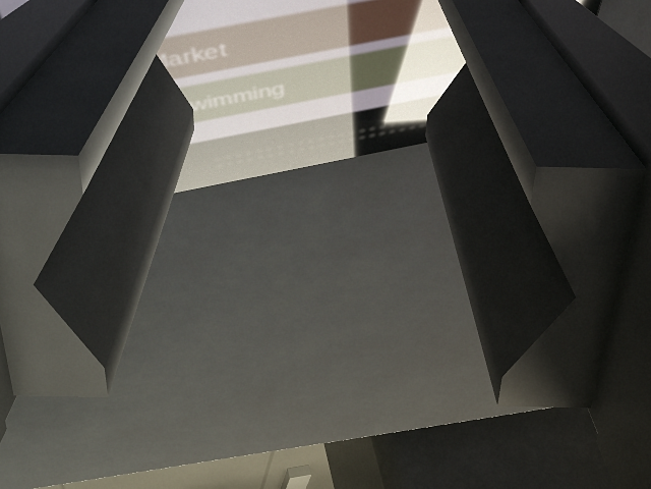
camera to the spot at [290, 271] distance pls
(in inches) Approximately 11.0 inches.
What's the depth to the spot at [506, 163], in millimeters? Approximately 87 millimeters.
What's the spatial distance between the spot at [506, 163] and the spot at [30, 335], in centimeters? Approximately 4.8 centimeters.
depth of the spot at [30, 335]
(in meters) Approximately 0.067 meters.
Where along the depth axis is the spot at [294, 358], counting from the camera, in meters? Approximately 0.333 meters.
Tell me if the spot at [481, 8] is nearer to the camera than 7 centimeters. No.
